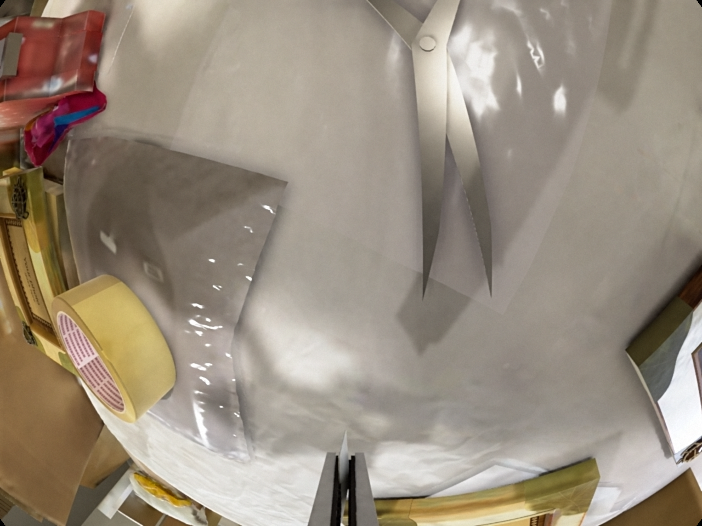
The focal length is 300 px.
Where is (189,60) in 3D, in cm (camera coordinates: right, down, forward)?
(-8.6, -10.8, 11.8)

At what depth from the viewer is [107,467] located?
878 millimetres

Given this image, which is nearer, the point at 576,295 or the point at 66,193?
the point at 576,295

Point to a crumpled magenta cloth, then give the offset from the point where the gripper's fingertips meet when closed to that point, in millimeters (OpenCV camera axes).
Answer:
(64, 114), offset (-203, -210, 3)

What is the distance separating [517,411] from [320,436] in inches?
5.31

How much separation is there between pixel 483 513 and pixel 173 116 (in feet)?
1.125

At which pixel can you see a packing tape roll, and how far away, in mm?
[111, 358], 123 mm

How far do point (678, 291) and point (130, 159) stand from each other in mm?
330

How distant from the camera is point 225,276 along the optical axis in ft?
0.478

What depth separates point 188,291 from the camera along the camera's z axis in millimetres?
148

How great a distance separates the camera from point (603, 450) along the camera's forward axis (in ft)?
0.465

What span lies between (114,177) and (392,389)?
21.0 cm

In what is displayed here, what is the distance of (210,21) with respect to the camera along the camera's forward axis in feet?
0.353

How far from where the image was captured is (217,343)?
0.168m

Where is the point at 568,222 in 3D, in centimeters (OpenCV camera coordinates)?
(9.5, -1.8, 10.6)

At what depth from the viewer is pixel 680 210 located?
8.3 centimetres

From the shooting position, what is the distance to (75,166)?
0.488ft

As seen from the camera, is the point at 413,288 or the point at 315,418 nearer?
the point at 413,288

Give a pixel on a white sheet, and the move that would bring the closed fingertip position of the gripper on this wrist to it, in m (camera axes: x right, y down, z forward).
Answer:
(503, 477), offset (0.119, 0.061, 0.044)

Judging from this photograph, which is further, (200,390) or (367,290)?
(200,390)

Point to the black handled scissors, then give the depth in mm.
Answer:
[437,92], 93 mm
